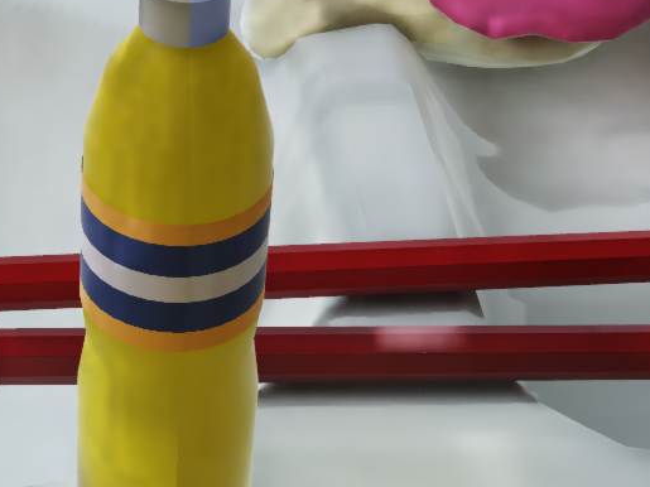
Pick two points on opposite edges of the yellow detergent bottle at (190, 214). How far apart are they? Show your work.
True span ≈ 6.1 cm
Endpoints: (80, 213), (269, 216)
Span in pixels = sqrt((269 - 80)^2 + (216 - 213)^2) = 189 px
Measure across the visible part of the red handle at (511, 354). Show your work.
True span ≈ 2.2 cm
Endpoints: (511, 325), (512, 380)
Span in pixels = sqrt((512 - 511)^2 + (380 - 325)^2) = 55 px
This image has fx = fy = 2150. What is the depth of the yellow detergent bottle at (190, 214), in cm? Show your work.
Depth = focal length * true span / span in pixels = 2150 * 6.1 / 189 = 69.4 cm
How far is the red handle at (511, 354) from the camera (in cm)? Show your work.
Depth = focal length * true span / span in pixels = 2150 * 2.2 / 55 = 86.0 cm
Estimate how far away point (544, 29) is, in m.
1.043
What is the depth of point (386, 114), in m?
1.002
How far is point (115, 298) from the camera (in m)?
0.694
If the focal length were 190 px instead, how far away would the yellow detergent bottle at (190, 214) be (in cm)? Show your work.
Depth = focal length * true span / span in pixels = 190 * 6.1 / 189 = 6.1 cm
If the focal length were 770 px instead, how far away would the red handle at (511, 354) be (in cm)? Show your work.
Depth = focal length * true span / span in pixels = 770 * 2.2 / 55 = 30.8 cm
